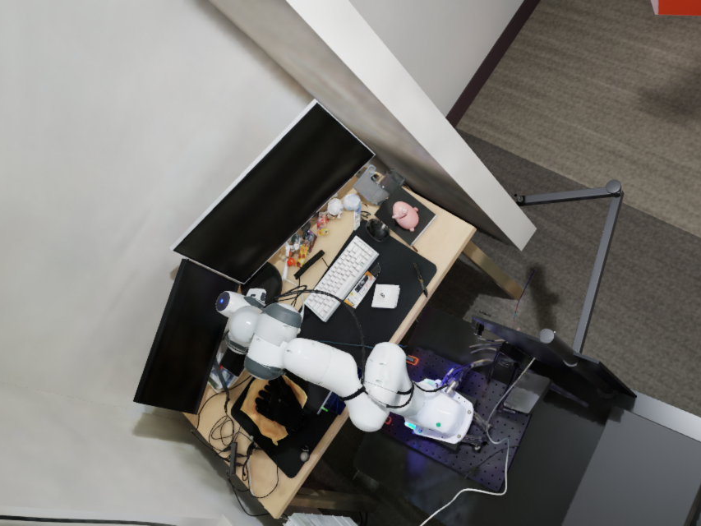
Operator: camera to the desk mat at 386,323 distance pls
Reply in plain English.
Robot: 2.47 m, roughly.
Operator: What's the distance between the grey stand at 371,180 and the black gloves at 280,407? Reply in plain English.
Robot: About 0.89 m.
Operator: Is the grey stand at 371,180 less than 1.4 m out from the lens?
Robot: nope
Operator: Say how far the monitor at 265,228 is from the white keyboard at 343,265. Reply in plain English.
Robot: About 0.32 m, straight-line.
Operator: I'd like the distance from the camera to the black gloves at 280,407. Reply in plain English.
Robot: Around 2.54 m.
